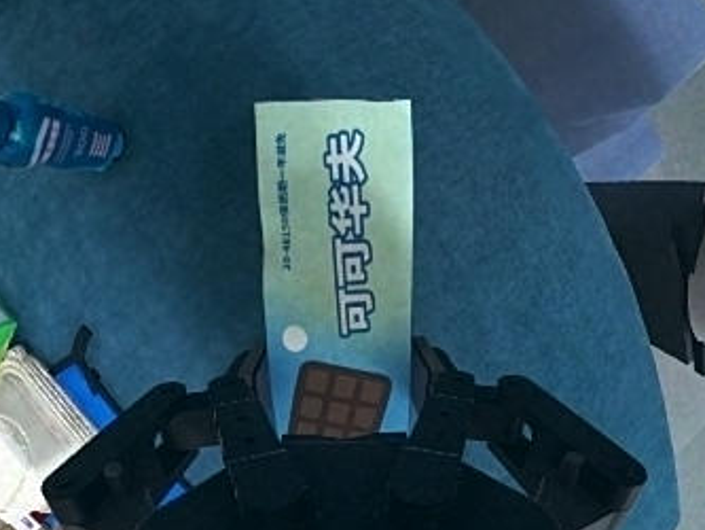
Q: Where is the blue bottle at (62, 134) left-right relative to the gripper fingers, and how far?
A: Left by 152 millimetres.
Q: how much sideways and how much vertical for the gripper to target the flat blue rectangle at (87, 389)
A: Left by 213 millimetres / down by 77 millimetres.
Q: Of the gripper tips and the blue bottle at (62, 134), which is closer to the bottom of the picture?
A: The gripper tips.
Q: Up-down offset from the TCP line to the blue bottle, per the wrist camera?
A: Up by 113 millimetres.
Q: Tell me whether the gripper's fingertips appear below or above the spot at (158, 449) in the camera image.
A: Above.
